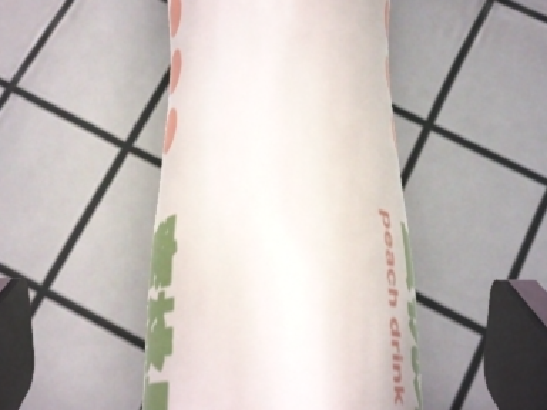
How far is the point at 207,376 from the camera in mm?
148

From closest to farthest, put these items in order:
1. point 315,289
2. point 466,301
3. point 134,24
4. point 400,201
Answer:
point 315,289 < point 400,201 < point 466,301 < point 134,24

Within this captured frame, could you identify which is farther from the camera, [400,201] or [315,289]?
[400,201]

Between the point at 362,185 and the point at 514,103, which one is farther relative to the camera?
the point at 514,103

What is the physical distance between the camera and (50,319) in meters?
0.207

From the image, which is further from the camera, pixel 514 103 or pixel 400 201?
pixel 514 103

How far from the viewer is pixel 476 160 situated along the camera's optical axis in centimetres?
22.1

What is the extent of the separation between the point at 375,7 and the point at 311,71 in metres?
0.029

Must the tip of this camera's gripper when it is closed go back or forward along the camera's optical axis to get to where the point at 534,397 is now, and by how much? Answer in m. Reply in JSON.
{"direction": "back", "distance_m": 0.030}

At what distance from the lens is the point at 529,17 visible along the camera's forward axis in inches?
9.18

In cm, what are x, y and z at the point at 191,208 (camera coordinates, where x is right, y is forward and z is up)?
(-1.7, 16.2, -0.1)

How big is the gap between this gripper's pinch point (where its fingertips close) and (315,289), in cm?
1.2

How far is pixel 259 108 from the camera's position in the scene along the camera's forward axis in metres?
0.164

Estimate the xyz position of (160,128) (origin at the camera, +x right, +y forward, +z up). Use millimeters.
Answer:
(-32, 223, 22)

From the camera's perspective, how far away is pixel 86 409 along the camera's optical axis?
7.88 inches

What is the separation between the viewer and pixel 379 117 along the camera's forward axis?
17.4 cm

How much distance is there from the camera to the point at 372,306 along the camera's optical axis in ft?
0.507

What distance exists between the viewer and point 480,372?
0.205 metres

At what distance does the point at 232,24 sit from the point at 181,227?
0.151 ft

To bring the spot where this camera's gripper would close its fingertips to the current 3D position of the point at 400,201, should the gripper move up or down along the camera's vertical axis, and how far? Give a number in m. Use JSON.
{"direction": "up", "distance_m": 0.022}

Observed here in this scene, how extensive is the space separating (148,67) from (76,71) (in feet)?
0.069

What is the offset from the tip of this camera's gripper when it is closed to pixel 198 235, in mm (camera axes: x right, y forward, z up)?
(-12, 5, 15)

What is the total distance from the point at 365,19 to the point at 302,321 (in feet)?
0.239

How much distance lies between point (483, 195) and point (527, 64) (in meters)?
0.042

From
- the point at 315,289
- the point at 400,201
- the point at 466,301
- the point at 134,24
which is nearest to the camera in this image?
the point at 315,289

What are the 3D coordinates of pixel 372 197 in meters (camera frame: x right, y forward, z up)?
(0.020, 0.163, 0.002)

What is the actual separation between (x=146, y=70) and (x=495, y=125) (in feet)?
0.330
